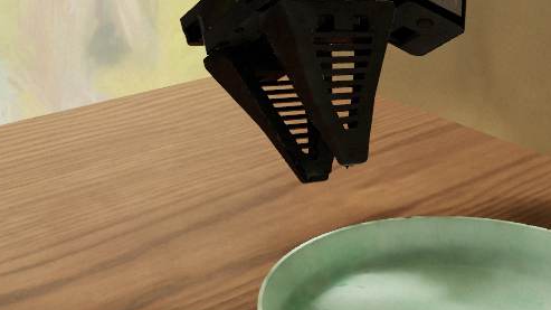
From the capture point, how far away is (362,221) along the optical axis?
53.5cm

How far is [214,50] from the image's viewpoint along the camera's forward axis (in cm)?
46.4

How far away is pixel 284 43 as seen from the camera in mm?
424

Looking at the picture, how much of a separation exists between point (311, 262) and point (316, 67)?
93 millimetres

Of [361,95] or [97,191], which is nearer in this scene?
[361,95]

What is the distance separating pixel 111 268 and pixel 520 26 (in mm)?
314

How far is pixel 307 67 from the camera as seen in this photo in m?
0.42

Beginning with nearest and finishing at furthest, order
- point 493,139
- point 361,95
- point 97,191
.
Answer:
point 361,95
point 97,191
point 493,139

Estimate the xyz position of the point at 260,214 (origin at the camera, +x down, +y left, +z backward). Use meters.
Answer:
(0.034, 0.008, -0.542)

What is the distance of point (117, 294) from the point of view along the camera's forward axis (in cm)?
45.8

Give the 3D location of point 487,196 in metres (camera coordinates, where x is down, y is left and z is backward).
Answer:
(0.025, -0.127, -0.568)

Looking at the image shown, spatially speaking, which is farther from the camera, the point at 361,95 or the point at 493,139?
the point at 493,139

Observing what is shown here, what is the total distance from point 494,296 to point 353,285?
6.6cm

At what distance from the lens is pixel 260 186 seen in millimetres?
577

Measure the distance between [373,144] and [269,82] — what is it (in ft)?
0.56

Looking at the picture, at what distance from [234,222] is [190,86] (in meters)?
0.24

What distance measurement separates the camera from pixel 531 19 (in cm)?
61.6

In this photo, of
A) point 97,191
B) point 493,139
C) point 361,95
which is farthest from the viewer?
point 493,139

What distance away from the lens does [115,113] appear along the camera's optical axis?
2.265 ft

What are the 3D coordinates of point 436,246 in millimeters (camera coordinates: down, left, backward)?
(47, -82, -482)

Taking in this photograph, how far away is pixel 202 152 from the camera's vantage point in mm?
625

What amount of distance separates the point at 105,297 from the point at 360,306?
122mm
